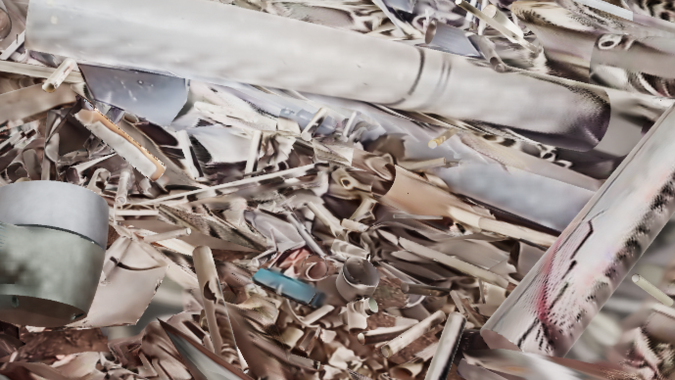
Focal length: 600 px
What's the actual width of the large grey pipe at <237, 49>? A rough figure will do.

0.2 m

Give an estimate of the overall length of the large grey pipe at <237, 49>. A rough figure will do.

1.3 m

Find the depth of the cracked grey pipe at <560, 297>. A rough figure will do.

1.1 m

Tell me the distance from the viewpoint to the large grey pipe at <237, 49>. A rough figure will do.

1.3 m

